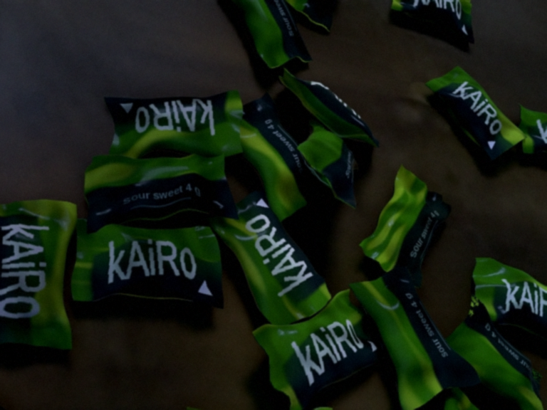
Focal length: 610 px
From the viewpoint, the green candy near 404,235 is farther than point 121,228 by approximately 3.5 centimeters.
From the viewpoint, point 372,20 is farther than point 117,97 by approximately 6.8 centimeters.
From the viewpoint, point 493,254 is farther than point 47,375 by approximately 7.6 centimeters.
